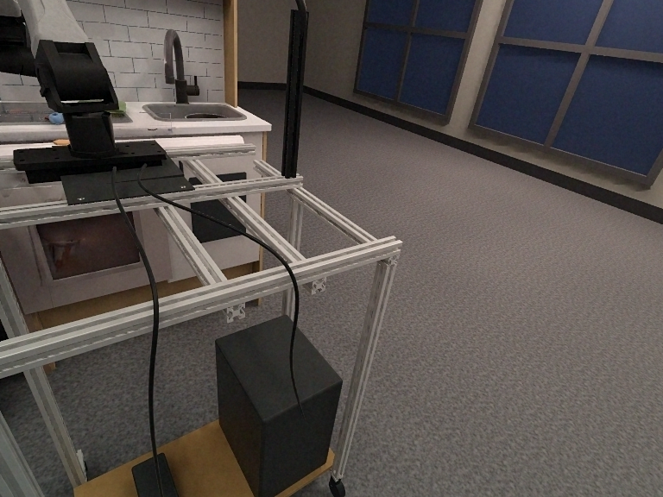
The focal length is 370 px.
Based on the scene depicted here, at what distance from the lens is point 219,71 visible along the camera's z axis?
1.14 meters

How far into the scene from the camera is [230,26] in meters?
1.05

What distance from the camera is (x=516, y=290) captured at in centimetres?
163.5

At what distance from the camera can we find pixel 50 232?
32.90 inches

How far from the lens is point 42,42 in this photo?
49.1 centimetres

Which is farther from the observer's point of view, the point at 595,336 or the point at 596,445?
the point at 595,336

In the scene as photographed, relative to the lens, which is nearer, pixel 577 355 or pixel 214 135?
pixel 214 135

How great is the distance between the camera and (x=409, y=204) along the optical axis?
233.4cm

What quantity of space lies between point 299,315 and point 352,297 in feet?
0.78

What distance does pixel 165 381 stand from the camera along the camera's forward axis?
1.02 m

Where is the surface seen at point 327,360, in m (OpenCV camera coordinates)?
(-0.012, 0.348, 1.155)

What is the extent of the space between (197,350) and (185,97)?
75.0 centimetres

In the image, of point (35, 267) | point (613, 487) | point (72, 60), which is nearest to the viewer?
point (72, 60)

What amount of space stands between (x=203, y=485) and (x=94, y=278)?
1.852 ft

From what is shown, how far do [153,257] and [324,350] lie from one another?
1.904 feet

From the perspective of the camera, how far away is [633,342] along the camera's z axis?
1422 mm

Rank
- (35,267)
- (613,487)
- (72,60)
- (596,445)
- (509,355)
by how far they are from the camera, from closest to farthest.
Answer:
(72,60) → (35,267) → (613,487) → (596,445) → (509,355)

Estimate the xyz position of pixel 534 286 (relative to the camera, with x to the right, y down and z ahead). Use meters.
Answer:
(0.924, 0.171, 1.685)

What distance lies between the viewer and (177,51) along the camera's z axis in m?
1.01

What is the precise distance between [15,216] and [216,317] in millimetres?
854

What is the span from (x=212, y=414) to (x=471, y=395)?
740 mm

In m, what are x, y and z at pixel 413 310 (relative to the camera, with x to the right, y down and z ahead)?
(0.313, 0.237, 1.423)

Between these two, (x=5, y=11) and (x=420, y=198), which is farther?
(x=420, y=198)
